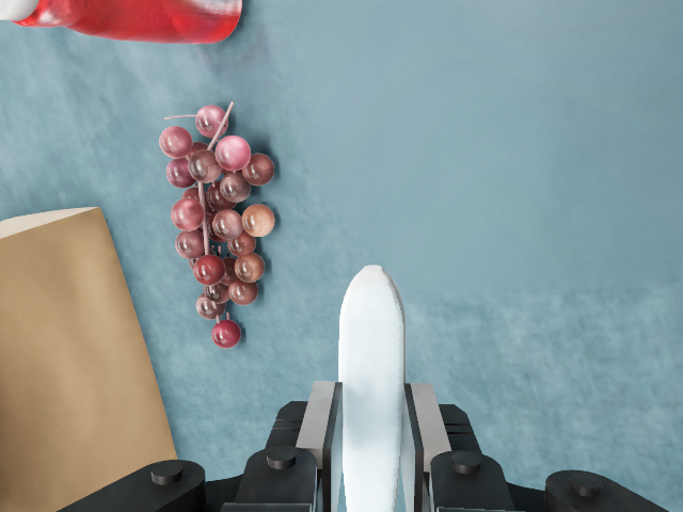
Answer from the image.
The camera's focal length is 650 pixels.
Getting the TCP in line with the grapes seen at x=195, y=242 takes eleven centimetres left and zero centimetres up.
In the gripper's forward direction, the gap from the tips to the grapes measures twenty-six centimetres.
